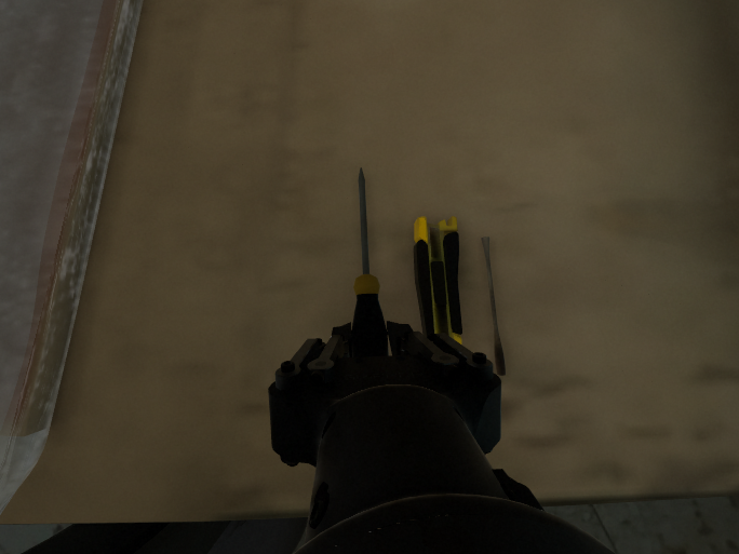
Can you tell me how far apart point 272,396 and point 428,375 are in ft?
0.205

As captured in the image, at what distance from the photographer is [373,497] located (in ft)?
0.175

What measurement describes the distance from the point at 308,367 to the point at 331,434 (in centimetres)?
3.8

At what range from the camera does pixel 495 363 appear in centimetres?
25.6

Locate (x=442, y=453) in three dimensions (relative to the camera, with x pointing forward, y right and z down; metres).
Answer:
(0.063, 0.015, 0.038)

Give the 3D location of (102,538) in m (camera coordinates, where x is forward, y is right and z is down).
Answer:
(0.449, -0.426, 0.418)

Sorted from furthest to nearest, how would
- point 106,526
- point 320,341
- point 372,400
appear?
point 106,526 > point 320,341 > point 372,400

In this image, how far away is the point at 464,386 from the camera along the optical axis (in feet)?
0.368

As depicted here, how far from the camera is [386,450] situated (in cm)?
6.3

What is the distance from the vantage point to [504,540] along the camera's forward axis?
3.4cm

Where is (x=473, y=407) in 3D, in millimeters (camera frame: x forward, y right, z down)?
(104, 36, 47)

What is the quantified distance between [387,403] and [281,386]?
0.161ft

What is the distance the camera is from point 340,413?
86 mm

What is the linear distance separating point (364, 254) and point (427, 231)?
0.218 feet

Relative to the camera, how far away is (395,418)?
2.88 inches

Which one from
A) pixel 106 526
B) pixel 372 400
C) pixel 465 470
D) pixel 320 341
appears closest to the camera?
pixel 465 470

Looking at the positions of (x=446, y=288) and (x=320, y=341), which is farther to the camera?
(x=446, y=288)

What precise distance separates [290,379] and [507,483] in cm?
7.5

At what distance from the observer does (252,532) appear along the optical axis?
0.789 m

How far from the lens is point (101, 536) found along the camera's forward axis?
455 millimetres

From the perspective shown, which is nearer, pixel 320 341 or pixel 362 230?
pixel 320 341

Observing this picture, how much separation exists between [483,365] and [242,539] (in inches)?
40.72

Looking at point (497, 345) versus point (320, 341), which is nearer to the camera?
point (320, 341)
